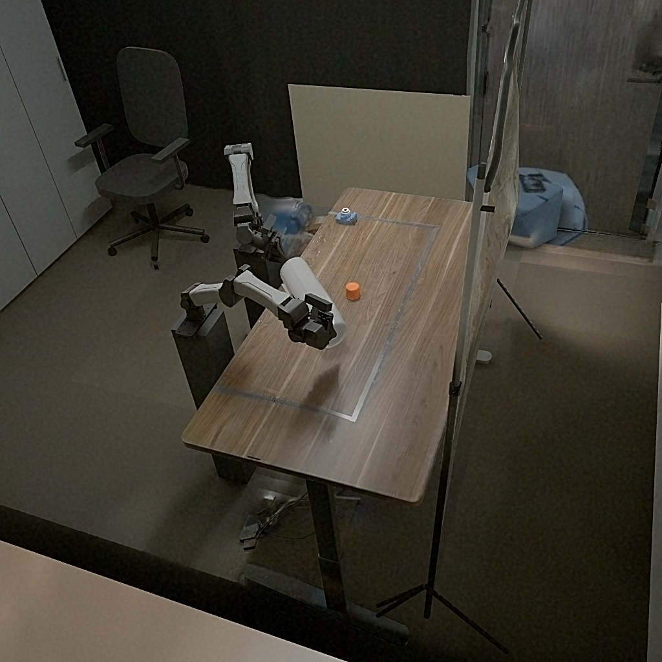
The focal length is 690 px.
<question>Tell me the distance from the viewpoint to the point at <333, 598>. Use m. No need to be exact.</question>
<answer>About 2.4 m</answer>
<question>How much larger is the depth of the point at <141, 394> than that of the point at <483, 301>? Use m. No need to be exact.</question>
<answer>About 1.0 m</answer>
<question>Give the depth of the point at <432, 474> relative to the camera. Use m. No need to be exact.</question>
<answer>About 2.9 m</answer>
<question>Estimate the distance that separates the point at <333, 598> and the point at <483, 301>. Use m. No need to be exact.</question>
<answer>About 1.2 m</answer>
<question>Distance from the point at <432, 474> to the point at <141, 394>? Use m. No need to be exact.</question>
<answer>About 1.5 m</answer>
